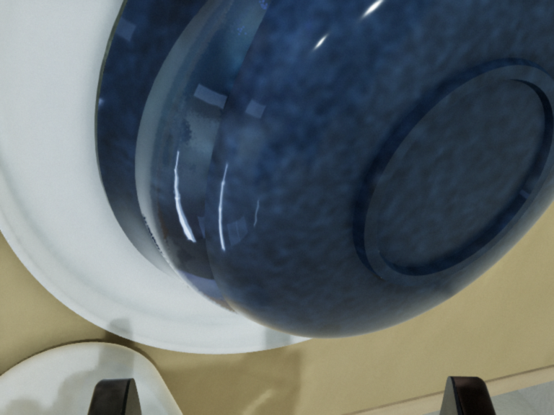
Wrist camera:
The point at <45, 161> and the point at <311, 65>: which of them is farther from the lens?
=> point at <45, 161>
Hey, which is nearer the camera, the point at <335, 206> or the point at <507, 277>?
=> point at <335, 206>
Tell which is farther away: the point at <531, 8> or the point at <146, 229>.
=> point at <146, 229>
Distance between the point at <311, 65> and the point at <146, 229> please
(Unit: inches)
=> 3.3
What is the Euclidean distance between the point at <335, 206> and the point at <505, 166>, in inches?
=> 2.4
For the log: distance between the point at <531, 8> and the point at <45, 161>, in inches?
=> 5.7
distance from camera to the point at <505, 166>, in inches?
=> 8.0
